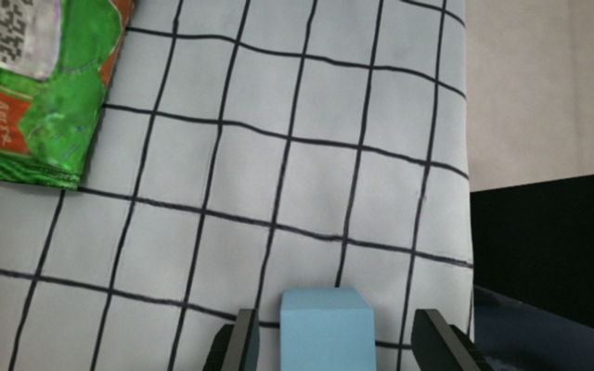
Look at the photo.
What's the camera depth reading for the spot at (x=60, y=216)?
Depth: 137 mm.
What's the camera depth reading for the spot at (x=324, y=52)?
Depth: 146 mm.
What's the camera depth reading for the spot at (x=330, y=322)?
Depth: 98 mm.
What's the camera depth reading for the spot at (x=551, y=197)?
Depth: 285 mm.
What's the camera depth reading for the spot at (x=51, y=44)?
Depth: 113 mm.
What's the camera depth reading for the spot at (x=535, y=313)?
Depth: 454 mm.
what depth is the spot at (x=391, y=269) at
The camera is 132 mm from the spot at (x=391, y=269).
